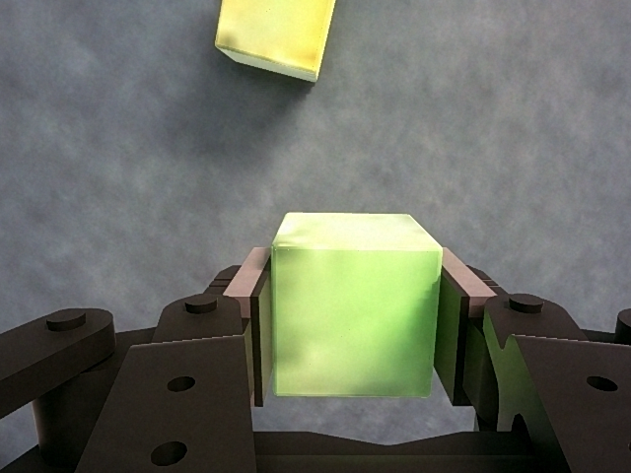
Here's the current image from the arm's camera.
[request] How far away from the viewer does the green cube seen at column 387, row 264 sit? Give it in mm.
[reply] 89 millimeters.
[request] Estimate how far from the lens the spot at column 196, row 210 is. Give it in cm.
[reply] 19.4 centimeters.
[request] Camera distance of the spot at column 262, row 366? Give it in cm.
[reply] 8.2 centimeters.
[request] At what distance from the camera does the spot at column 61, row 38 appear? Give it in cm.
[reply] 17.7 centimeters.
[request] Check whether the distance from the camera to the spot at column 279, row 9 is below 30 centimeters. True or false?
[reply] True.
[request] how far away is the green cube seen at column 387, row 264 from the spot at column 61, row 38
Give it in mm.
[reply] 169 millimeters.
